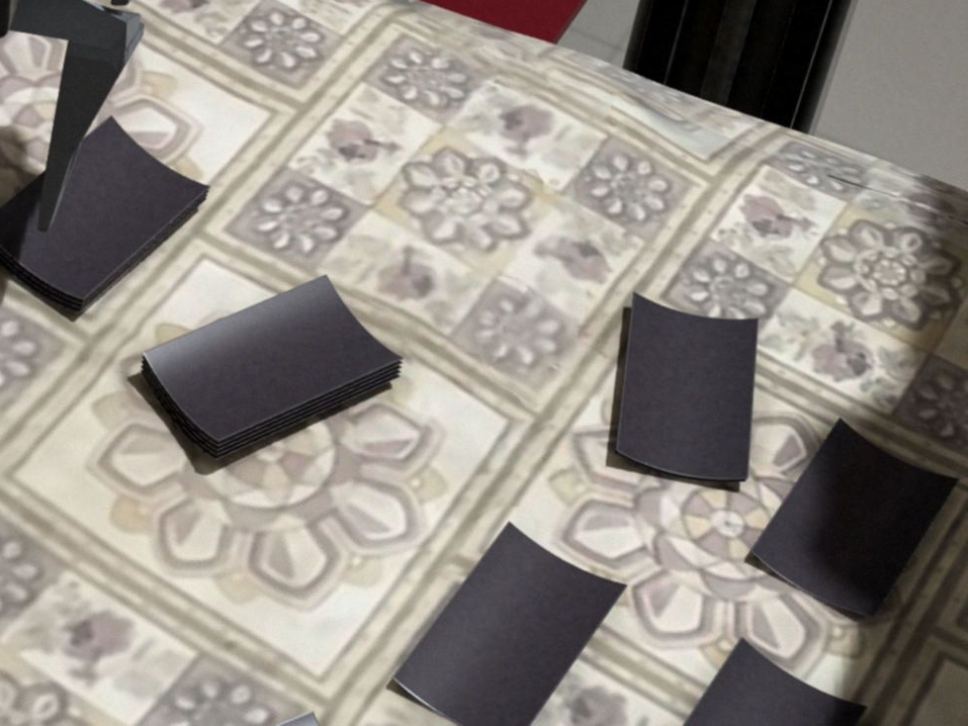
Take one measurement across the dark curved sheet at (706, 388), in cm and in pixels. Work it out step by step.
Physical span ≈ 4.9 cm
Opposite edges: (623, 380), (753, 394)
Apparent span = √((753 − 623)² + (394 − 380)²) = 131 px
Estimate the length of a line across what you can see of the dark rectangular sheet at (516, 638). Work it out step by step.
Physical span ≈ 4.8 cm
Opposite edges: (453, 594), (566, 672)
Apparent span = √((566 − 453)² + (672 − 594)²) = 137 px
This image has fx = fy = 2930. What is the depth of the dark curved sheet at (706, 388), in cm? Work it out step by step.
Depth = focal length × physical span / apparent span = 2930 × 4.9 / 131 = 109.6 cm
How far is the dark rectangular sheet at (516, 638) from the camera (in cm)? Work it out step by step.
Depth = focal length × physical span / apparent span = 2930 × 4.8 / 137 = 102.7 cm
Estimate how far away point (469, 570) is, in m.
1.021
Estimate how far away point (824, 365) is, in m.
1.113
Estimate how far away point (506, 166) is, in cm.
116.0
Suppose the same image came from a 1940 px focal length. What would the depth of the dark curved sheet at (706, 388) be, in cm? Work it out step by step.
Depth = focal length × physical span / apparent span = 1940 × 4.9 / 131 = 72.6 cm
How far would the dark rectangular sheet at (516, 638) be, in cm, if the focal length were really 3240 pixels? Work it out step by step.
Depth = focal length × physical span / apparent span = 3240 × 4.8 / 137 = 113.5 cm
